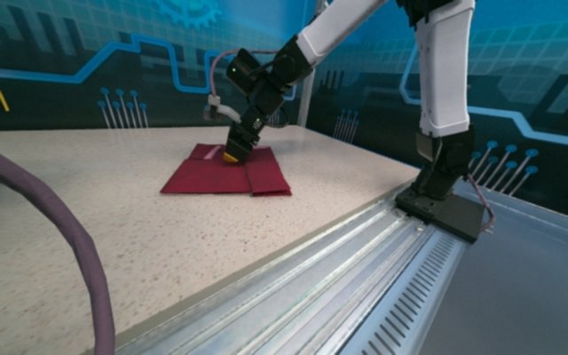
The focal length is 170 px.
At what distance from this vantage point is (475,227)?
30.7 cm

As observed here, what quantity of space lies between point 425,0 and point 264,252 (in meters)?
0.429

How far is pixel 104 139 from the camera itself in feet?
1.630

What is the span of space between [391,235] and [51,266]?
442mm

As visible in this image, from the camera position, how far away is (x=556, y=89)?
1.350 ft

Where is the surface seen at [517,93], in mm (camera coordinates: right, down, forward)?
(626, -224, 455)

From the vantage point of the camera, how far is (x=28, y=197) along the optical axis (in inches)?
2.37

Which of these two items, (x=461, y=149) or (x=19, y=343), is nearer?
(x=19, y=343)

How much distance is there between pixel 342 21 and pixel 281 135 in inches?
20.77

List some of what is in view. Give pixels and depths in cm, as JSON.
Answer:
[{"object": "shirt", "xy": [210, 170], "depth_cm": 38.7}]

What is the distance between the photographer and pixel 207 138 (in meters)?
0.627

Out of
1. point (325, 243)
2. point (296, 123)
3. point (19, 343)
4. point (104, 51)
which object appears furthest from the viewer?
point (296, 123)

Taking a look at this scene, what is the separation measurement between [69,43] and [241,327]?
33.09 inches

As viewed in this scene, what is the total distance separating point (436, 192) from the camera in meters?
0.356

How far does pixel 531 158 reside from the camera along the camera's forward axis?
457 millimetres

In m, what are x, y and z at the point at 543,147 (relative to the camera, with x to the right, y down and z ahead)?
(0.672, -0.077, 0.440)

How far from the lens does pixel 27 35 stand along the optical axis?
0.443 metres

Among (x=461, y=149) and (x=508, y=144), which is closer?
(x=461, y=149)
